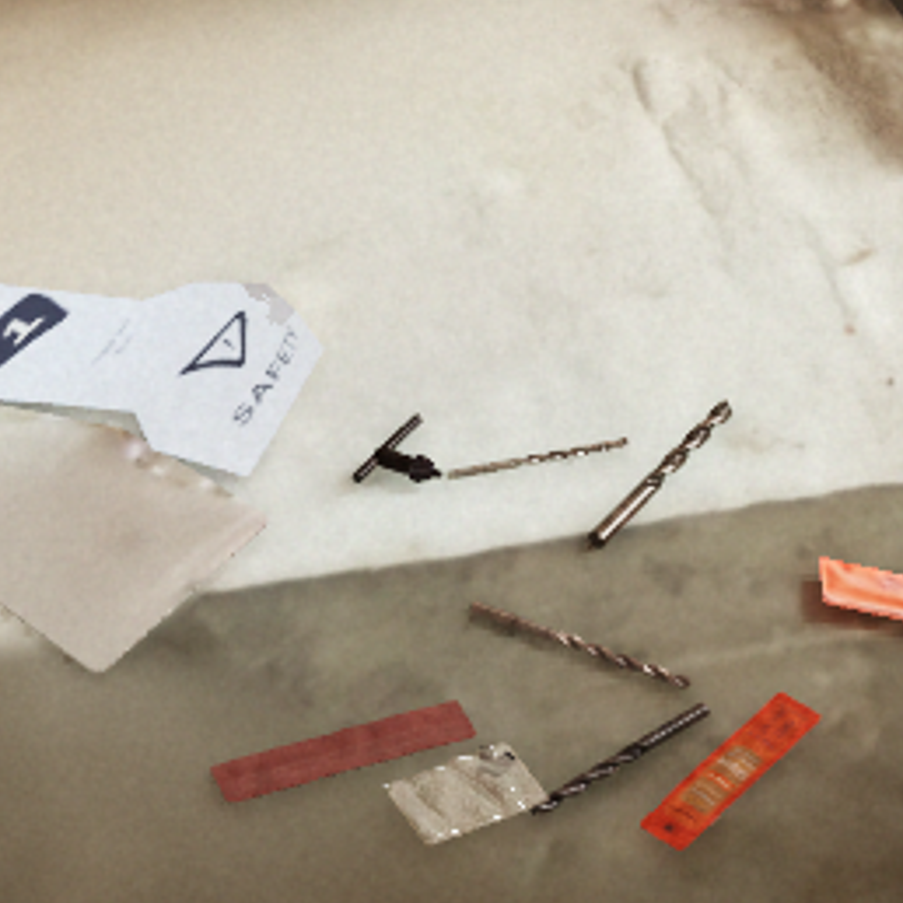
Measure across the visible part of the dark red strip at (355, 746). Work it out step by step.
Real span ~ 11.7 cm
Edge pixels: (217, 785), (465, 717)
Apparent span = sqrt((465 - 217)**2 + (785 - 717)**2) = 257 px
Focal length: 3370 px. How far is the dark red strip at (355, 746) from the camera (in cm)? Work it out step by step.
Depth = focal length * real span / apparent span = 3370 * 11.7 / 257 = 153.4 cm
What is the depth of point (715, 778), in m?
1.46
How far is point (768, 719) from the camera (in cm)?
148.6
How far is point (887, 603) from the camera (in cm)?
153.2
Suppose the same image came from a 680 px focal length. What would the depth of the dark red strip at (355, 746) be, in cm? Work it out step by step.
Depth = focal length * real span / apparent span = 680 * 11.7 / 257 = 31.0 cm
